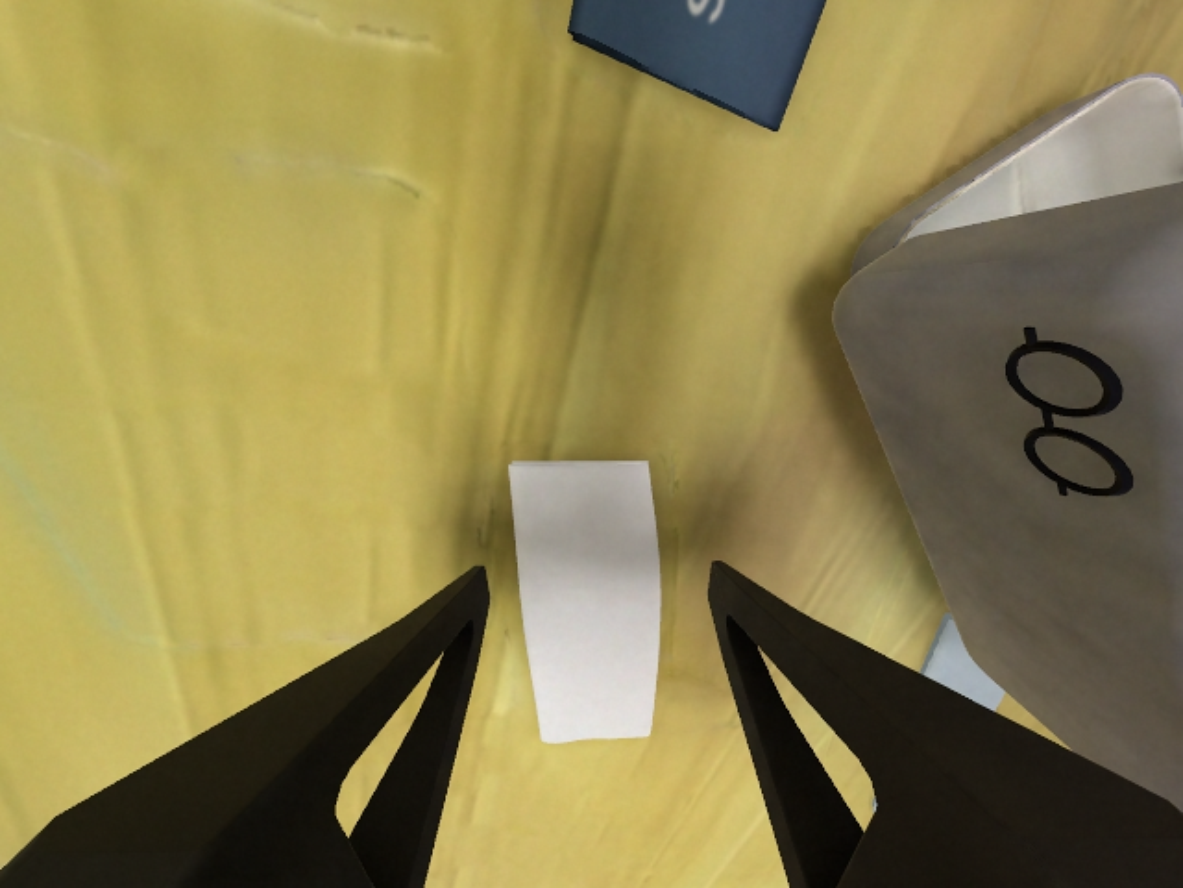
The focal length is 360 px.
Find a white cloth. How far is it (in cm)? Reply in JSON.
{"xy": [583, 609], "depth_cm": 14.6}
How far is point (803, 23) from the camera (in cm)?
8.2
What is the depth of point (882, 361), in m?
0.078
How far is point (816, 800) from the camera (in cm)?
7.2
